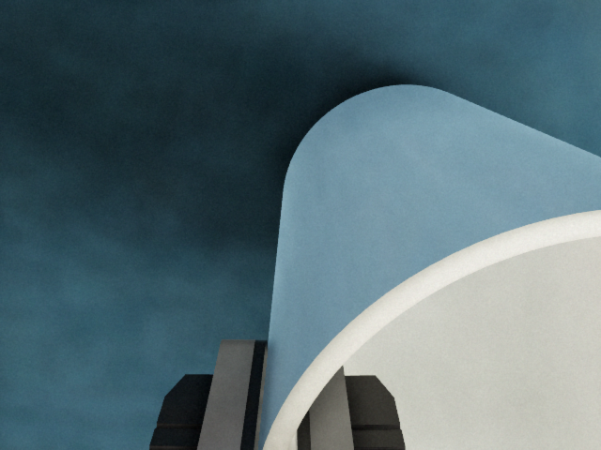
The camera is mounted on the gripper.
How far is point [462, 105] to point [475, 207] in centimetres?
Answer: That's roughly 6.3cm.
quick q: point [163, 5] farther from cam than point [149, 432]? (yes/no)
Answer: No
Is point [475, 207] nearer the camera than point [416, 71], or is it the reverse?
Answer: Point [475, 207], I think.
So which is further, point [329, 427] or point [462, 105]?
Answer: Point [462, 105] is the farther one.
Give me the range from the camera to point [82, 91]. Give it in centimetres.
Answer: Close to 17.6cm.
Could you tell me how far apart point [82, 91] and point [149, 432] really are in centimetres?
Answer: About 11.9cm.
